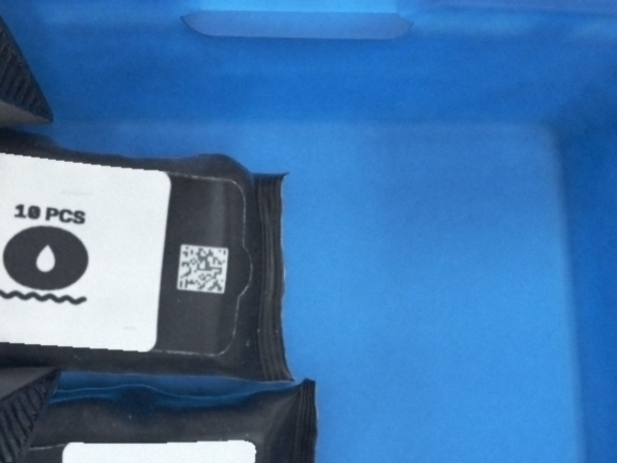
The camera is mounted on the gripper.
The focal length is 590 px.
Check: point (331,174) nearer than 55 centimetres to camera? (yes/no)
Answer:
Yes
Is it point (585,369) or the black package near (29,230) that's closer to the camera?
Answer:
The black package near (29,230)
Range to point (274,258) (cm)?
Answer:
18.6 centimetres
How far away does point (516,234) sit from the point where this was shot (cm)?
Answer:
27.6 centimetres
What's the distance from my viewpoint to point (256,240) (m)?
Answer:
0.181 metres
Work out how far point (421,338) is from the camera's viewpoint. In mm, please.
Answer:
262 millimetres
